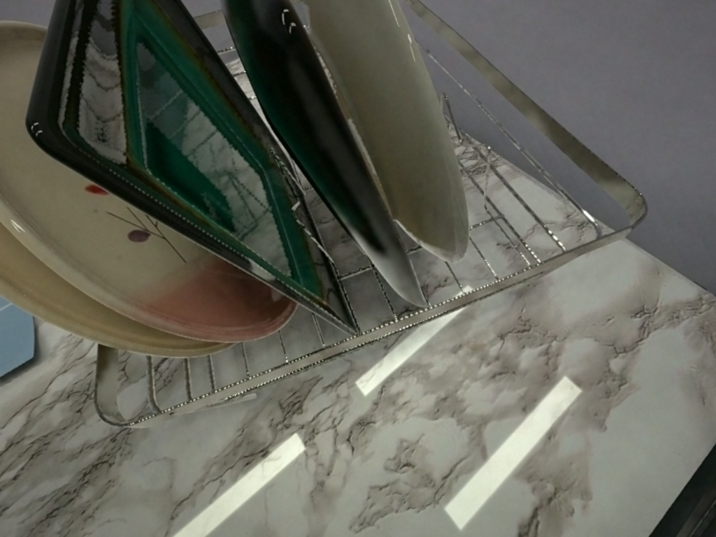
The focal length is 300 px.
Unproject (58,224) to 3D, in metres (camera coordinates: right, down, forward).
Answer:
(-0.120, -0.018, 0.122)

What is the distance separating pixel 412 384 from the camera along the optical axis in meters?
0.240

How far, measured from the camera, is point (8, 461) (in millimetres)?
237

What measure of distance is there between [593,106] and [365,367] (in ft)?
1.033

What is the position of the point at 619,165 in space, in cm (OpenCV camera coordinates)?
(25.1, -9.9, 29.2)

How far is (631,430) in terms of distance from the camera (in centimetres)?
21.5

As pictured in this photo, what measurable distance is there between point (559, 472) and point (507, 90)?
28.1cm

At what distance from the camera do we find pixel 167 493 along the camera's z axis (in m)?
0.219

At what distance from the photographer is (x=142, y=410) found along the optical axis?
24.7cm

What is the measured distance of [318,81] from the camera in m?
0.062

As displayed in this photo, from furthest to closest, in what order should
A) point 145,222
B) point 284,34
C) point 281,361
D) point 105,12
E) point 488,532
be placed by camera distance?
point 281,361, point 488,532, point 145,222, point 105,12, point 284,34

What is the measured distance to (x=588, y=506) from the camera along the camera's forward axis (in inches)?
7.76

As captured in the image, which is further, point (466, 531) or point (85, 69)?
point (466, 531)

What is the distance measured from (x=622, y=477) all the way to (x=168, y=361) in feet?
1.158

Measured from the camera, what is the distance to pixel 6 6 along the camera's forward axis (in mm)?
346

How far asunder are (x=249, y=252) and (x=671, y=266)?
1.350 feet

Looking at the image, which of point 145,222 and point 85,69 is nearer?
point 85,69

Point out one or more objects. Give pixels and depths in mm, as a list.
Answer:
- metal dish rack [605, 180]: 190 mm
- black plate [354, 194]: 98 mm
